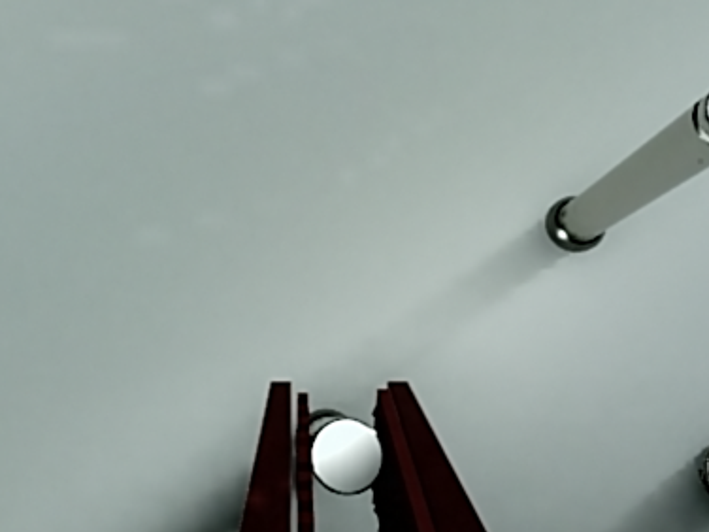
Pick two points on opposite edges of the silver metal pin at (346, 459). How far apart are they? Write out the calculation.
Actual size ≈ 1.2 cm
Opposite edges: (346, 417), (346, 496)
Size in pixels = 496 - 417 = 79 px
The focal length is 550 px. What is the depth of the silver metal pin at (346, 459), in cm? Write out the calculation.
Distance from the camera = focal length × actual size / size in pixels = 550 × 1.2 / 79 = 8.4 cm
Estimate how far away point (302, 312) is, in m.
0.15
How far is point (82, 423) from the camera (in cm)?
14.4
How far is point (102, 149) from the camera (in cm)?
16.1
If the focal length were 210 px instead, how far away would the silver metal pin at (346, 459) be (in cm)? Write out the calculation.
Distance from the camera = focal length × actual size / size in pixels = 210 × 1.2 / 79 = 3.2 cm
